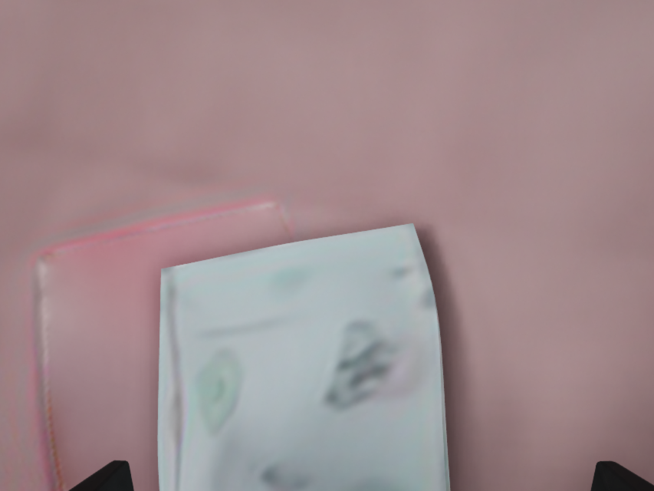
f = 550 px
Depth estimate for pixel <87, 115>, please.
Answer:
The depth is 15.7 centimetres.
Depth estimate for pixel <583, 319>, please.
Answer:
The depth is 15.1 centimetres.
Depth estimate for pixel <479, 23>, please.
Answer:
The depth is 15.5 centimetres.
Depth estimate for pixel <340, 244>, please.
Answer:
The depth is 14.1 centimetres.
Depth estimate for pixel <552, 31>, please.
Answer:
The depth is 15.5 centimetres.
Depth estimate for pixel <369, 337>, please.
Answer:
The depth is 13.3 centimetres.
